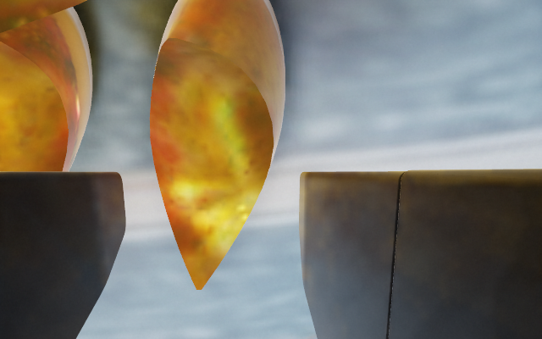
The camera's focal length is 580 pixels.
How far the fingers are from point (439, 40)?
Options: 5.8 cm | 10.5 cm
5.8 cm
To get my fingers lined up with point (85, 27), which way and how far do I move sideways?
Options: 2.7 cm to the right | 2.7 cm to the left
2.7 cm to the left
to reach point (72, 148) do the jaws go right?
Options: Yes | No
No
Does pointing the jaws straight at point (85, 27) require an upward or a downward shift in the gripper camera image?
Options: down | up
up
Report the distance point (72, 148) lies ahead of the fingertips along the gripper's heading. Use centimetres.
1.5 cm
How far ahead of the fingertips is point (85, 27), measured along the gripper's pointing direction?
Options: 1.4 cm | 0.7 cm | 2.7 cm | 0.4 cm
2.7 cm
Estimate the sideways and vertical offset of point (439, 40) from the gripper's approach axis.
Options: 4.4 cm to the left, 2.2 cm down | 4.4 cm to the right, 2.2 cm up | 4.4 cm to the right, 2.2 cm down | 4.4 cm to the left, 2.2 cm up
4.4 cm to the right, 2.2 cm up
